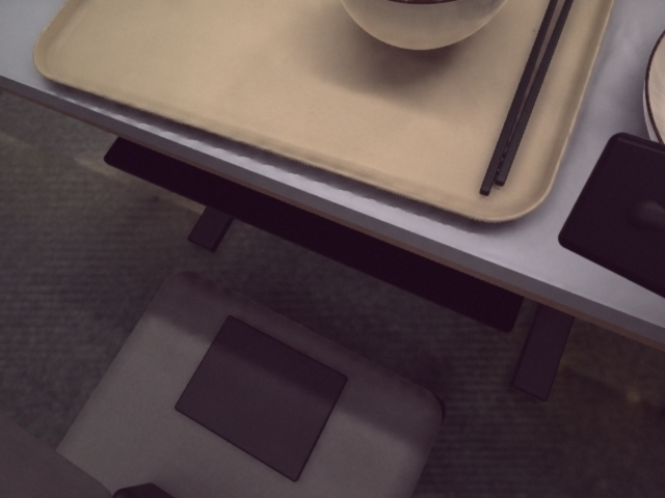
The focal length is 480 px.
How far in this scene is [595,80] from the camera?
1.002 ft

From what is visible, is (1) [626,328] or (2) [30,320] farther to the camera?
(2) [30,320]

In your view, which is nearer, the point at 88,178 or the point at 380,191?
the point at 380,191

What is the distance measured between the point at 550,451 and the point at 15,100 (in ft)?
4.559

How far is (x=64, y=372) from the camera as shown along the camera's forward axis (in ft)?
2.971

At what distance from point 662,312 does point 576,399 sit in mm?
636

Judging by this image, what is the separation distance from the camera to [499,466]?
775mm

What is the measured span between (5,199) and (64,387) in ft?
1.537

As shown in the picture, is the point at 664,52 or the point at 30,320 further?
the point at 30,320

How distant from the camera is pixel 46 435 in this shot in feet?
2.843

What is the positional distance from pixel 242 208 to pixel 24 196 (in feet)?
2.985

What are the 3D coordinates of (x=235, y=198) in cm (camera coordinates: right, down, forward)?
(-8.2, -4.2, 40.1)

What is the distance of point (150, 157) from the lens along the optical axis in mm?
425

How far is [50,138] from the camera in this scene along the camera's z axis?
111.5cm

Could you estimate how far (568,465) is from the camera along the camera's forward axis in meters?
0.765

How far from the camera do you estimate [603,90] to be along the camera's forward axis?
11.89 inches

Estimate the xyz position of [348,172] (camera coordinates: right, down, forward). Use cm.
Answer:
(1.0, -4.7, 29.5)
